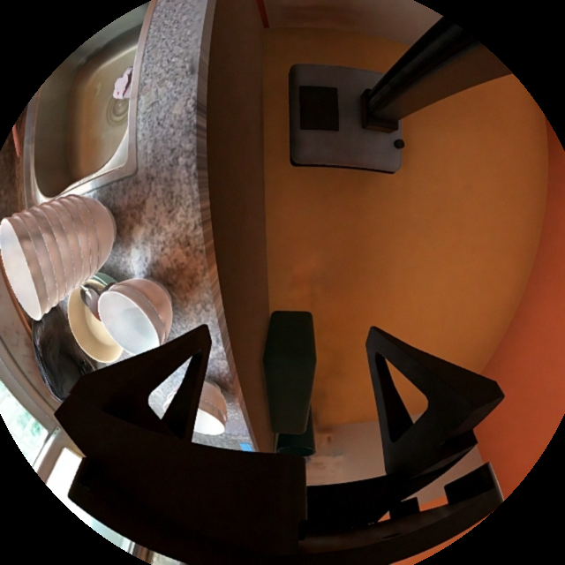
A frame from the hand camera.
Prompt: How far away from the viewer does the dark bin at 290,401 sit? Use inches. No need to be exact. Use a full sentence.
Response: The range from the camera to the dark bin at 290,401 is 41 in.

Prompt: How far away from the viewer does the white bowls at 124,319 sit? Use inches. No need to be exact. Use a full sentence.
Response: The range from the camera to the white bowls at 124,319 is 10 in.

Prompt: How far away from the viewer does the point at 296,396 sit? Use inches. No need to be exact. Use a full sentence.
Response: The range from the camera to the point at 296,396 is 40 in.

Prompt: How far away from the viewer does the point at 131,322 sit? Use inches. No need to be exact. Use a full sentence.
Response: The range from the camera to the point at 131,322 is 10 in.

